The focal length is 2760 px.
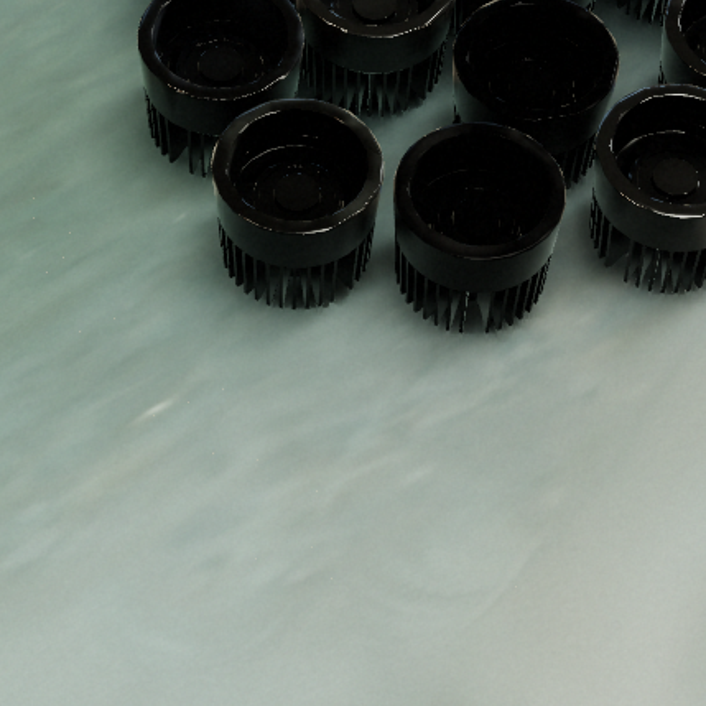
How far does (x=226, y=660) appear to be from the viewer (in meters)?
0.896

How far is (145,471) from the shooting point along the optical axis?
93.4 centimetres

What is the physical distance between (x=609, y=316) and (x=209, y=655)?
0.634 feet

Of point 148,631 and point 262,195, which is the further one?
point 262,195

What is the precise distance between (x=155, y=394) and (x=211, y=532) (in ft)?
0.191

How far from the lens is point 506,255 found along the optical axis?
3.044ft

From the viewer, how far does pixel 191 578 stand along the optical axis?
0.912 metres

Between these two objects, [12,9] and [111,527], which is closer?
[111,527]

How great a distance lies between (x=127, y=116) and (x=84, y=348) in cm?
10.4

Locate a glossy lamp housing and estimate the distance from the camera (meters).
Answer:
[650,150], 0.977 meters

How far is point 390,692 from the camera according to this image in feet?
2.926

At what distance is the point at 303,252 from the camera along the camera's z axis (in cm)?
94.0

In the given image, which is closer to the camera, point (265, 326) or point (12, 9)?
point (265, 326)

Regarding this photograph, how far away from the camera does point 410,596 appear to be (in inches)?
35.88

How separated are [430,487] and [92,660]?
129 millimetres

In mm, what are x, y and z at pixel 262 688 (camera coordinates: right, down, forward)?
(-29, 108, 891)

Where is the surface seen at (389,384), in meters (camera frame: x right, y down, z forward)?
(0.013, 0.011, 0.957)

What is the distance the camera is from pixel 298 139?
3.187ft
